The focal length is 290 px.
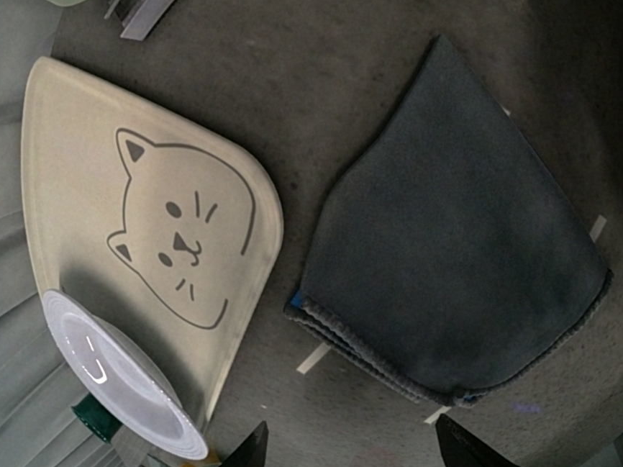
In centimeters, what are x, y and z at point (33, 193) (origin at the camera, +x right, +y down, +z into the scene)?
(-27.7, -3.5, 19.3)

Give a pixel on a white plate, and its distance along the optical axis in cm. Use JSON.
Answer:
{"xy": [132, 399], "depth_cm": 26.5}

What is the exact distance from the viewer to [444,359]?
0.391 ft

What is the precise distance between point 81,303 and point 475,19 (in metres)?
0.374

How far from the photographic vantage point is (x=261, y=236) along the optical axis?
12.9 cm

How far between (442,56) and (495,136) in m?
0.034

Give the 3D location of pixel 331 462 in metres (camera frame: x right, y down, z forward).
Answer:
(0.016, 0.218, 0.217)

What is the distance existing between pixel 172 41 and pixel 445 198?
147 mm

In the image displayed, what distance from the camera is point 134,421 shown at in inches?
10.00

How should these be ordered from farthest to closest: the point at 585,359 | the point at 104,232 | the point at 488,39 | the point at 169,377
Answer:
the point at 169,377 → the point at 104,232 → the point at 585,359 → the point at 488,39

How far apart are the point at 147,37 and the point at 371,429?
291 mm

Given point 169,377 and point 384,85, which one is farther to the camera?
point 169,377

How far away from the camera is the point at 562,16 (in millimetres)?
62

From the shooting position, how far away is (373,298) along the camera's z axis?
116 mm

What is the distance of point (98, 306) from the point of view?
217 mm

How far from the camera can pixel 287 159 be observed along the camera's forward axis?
12.0cm

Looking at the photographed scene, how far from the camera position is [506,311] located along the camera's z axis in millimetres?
104

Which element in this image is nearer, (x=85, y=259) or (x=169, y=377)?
(x=85, y=259)
